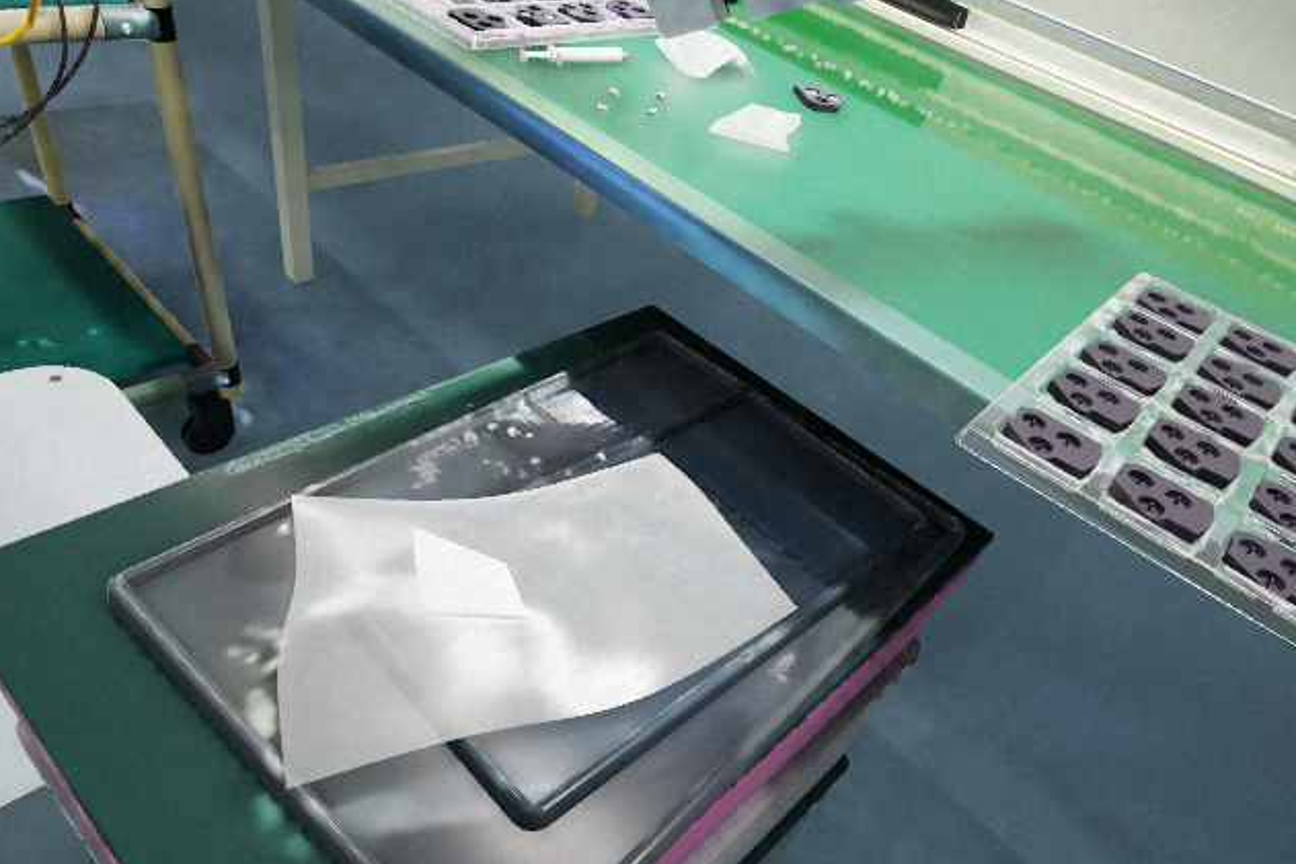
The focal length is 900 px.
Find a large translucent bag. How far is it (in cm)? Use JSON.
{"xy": [658, 577], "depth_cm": 54.2}
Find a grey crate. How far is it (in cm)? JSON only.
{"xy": [822, 750], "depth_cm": 67.1}
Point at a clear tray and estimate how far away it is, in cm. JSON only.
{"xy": [420, 5], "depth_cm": 74.3}
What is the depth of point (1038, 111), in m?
0.931
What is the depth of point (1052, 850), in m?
1.185
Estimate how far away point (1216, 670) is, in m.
1.502
